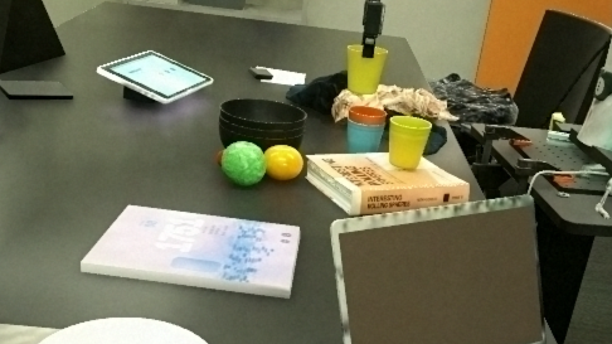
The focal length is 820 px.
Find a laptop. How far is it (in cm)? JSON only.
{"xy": [421, 271], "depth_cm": 89.7}
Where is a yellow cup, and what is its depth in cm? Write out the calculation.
Pixel: (369, 76)
Edge pixels: (347, 69), (382, 69)
Apparent size = 382 - 347 = 35 px
Physical size ≈ 6.7 cm
Depth = focal length · physical size / apparent size = 820 · 6.7 / 35 = 157.0 cm
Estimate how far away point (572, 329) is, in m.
2.687
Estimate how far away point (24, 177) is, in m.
1.392
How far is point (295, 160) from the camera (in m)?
1.498
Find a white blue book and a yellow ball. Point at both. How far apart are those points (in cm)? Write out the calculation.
White blue book: pixel (246, 243), depth ≈ 120.4 cm
Yellow ball: pixel (289, 163), depth ≈ 149.1 cm
Gap in the image plane ≈ 15.7 cm
Depth gap = 149.1 - 120.4 = 28.7 cm
Total distance = √(gap in the image plane² + depth gap²) = √(15.7² + 28.7²) = 32.7 cm
